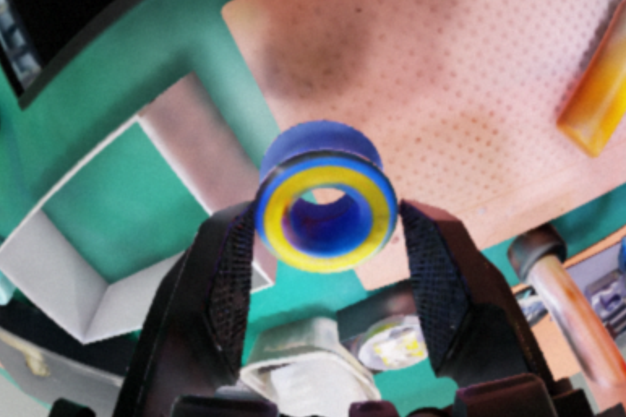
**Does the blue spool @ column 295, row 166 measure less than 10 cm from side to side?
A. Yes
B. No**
A

